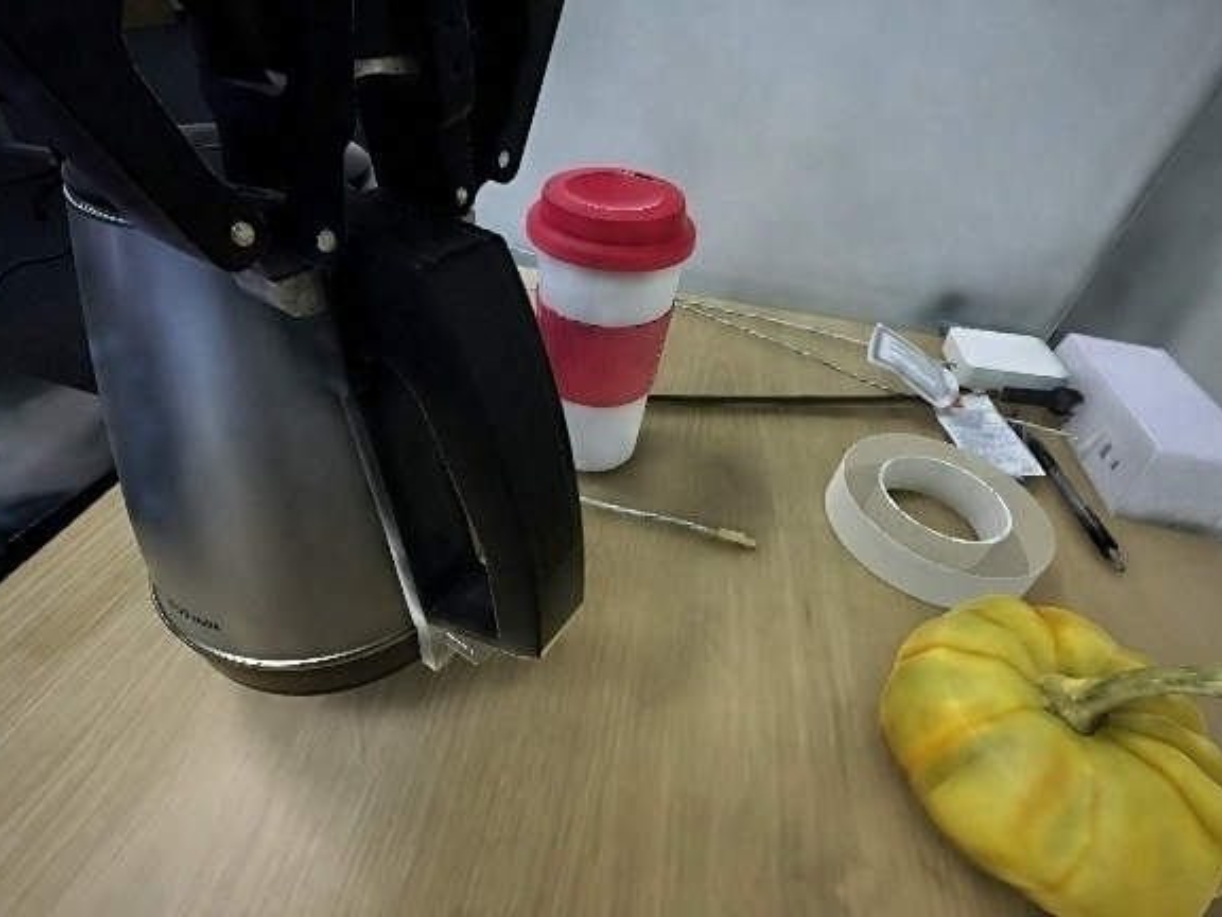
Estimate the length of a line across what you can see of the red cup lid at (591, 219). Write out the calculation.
True span ≈ 8.9 cm
Edges: (526, 219), (691, 219)
Apparent span = 691 − 526 = 165 px
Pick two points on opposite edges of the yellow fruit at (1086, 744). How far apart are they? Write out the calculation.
True span ≈ 11.6 cm
Edges: (1045, 910), (1113, 641)
Apparent span = √((1113 − 1045)² + (910 − 641)²) = 277 px
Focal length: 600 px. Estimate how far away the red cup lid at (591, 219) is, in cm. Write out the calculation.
Depth = focal length × true span / apparent span = 600 × 8.9 / 165 = 32.4 cm
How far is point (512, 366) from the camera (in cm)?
14.8
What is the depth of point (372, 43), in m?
0.121
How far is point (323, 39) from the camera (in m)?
0.106
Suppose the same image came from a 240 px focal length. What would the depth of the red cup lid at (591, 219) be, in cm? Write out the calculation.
Depth = focal length × true span / apparent span = 240 × 8.9 / 165 = 12.9 cm
